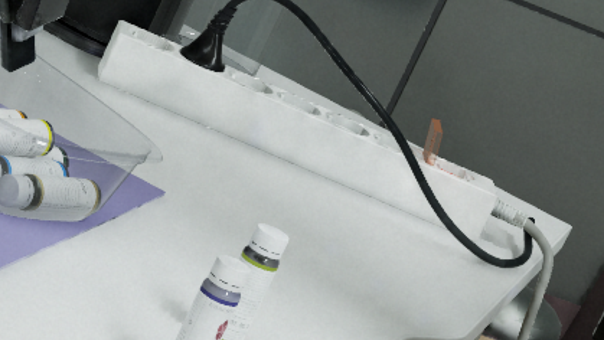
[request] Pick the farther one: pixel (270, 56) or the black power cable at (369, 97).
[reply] Pixel (270, 56)
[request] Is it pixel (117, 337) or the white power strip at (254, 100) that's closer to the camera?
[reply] Pixel (117, 337)
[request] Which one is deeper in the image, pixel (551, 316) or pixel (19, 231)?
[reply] Pixel (551, 316)
